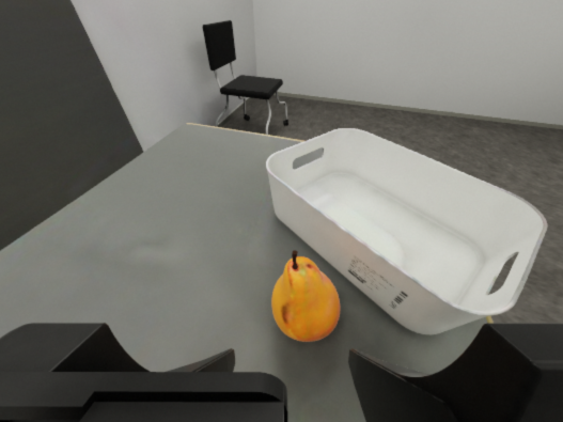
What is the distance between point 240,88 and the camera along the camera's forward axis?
5.838ft

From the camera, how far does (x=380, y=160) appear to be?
375mm

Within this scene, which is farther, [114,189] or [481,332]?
[114,189]

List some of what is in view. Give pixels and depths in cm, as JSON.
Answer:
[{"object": "white plastic basket", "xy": [448, 255], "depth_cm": 29.9}, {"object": "orange pear", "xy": [295, 309], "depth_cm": 19.1}, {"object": "office chair", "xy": [251, 88], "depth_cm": 178.6}]

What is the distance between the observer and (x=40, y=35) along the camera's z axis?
2.636 ft

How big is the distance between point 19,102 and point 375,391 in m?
1.245

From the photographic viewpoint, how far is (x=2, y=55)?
0.729 metres

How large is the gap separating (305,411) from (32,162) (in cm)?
119.9

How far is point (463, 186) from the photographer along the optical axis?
0.297 meters

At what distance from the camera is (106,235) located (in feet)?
1.060

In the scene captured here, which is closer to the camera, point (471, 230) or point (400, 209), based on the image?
point (471, 230)

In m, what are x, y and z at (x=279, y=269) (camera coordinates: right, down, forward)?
(-0.001, 0.078, 0.285)

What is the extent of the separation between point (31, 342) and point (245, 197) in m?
0.347

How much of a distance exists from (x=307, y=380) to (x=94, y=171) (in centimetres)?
129.4

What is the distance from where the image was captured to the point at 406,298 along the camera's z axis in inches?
7.83

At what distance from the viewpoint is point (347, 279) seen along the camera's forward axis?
0.903 ft

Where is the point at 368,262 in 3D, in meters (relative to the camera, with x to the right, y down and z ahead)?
(0.088, 0.052, 0.215)

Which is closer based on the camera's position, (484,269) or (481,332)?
(481,332)
